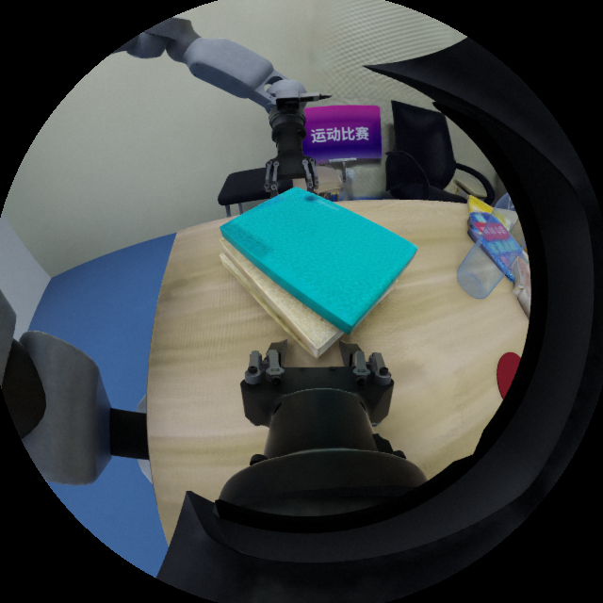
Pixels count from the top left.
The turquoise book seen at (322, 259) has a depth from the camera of 19.9 cm.
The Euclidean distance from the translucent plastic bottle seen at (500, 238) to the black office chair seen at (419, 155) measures 128.4 cm.
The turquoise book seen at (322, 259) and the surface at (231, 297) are 15.0 cm apart.
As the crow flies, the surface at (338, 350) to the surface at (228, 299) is 16.1 cm.
